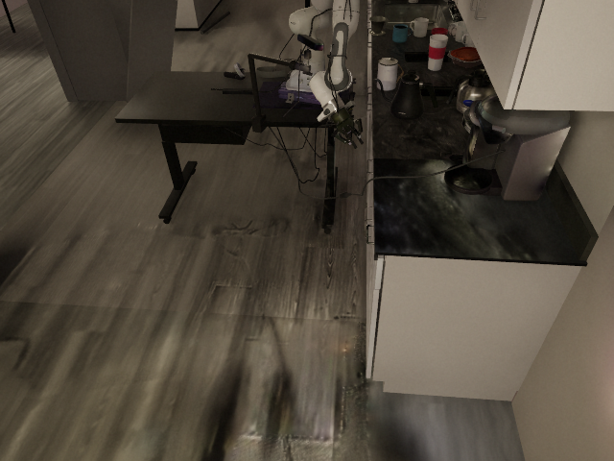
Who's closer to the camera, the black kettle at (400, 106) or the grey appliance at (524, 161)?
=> The grey appliance.
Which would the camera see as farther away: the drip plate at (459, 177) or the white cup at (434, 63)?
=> The white cup.
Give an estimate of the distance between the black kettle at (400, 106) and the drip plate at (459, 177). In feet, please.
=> About 1.7 ft.
